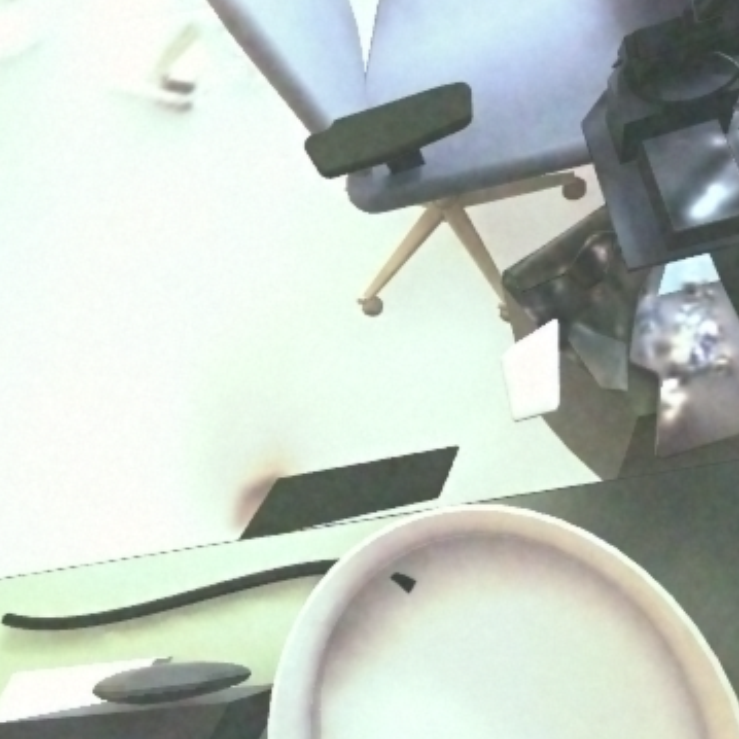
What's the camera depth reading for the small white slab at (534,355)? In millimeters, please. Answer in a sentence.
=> I'd say 369 mm.
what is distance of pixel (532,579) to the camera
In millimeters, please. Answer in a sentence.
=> The depth is 334 mm.
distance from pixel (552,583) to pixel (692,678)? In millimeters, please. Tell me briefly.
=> roughly 85 mm
